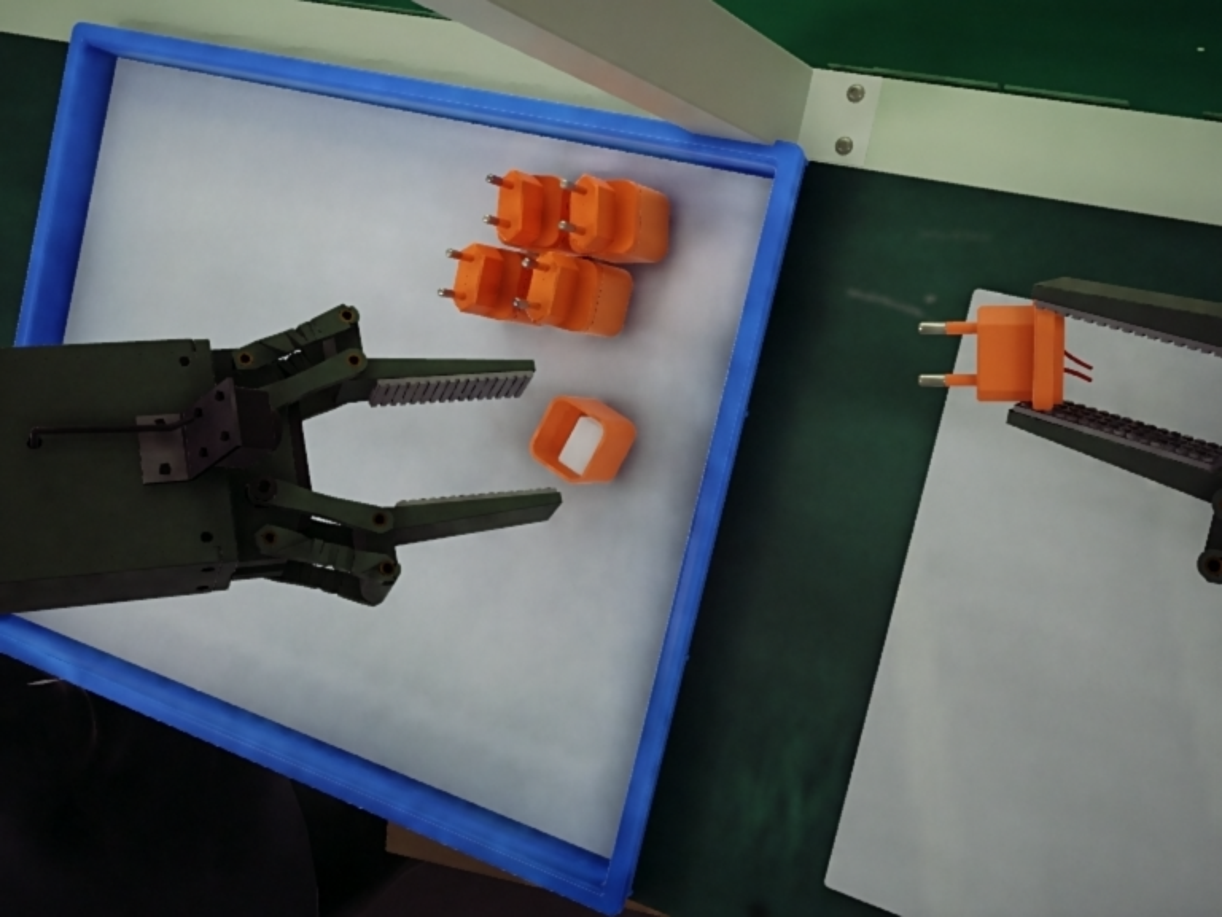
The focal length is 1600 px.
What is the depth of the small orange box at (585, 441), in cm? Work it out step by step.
Actual size: about 4.3 cm
Endpoints: (542, 419), (621, 461)
Size in pixels = sqrt((621 - 542)^2 + (461 - 419)^2) = 89 px
Distance = focal length * actual size / size in pixels = 1600 * 4.3 / 89 = 77.3 cm
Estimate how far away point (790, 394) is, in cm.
72.5
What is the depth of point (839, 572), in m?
0.713
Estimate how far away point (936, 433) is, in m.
0.694
